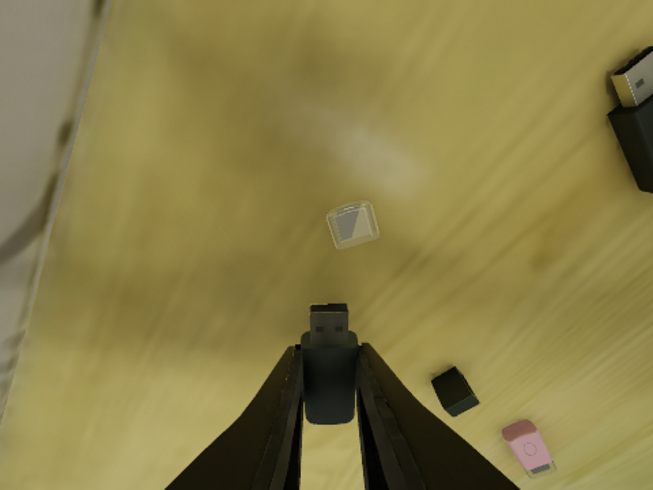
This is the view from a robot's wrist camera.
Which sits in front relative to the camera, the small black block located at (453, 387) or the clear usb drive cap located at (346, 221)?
the clear usb drive cap
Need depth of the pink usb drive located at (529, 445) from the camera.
about 6.5 inches
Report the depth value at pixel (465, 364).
about 5.7 inches
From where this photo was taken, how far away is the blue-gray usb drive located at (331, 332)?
about 3.2 inches
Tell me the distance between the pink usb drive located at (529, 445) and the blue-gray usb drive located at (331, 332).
about 7.0 inches
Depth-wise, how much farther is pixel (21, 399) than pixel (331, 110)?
about 1.9 inches
